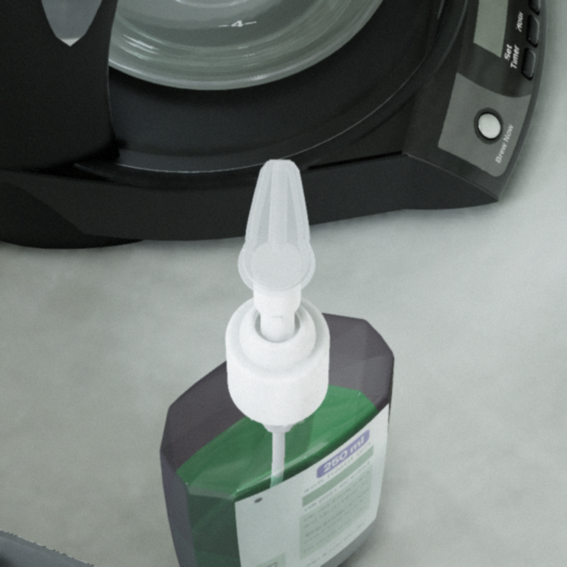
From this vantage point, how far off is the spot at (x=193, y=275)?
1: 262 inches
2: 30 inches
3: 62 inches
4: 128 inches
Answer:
2
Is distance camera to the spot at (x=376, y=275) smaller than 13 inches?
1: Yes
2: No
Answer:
2
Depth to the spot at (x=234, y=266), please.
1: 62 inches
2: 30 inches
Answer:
2
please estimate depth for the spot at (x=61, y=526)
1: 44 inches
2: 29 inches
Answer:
2
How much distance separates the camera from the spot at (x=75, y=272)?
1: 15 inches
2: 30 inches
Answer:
2
